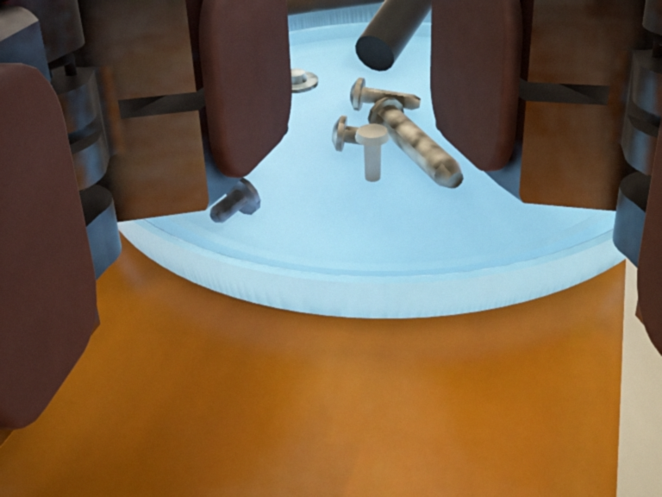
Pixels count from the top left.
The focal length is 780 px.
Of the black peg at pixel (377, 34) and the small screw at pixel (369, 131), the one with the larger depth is the black peg.
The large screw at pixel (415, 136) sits 15.7 centimeters from the camera.
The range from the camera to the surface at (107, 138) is 10.5 centimeters.
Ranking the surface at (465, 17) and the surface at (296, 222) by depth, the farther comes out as the surface at (296, 222).
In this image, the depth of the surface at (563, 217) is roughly 14.3 centimeters.
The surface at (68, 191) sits 7.5 centimeters from the camera.
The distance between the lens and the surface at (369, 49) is 19.5 centimeters.
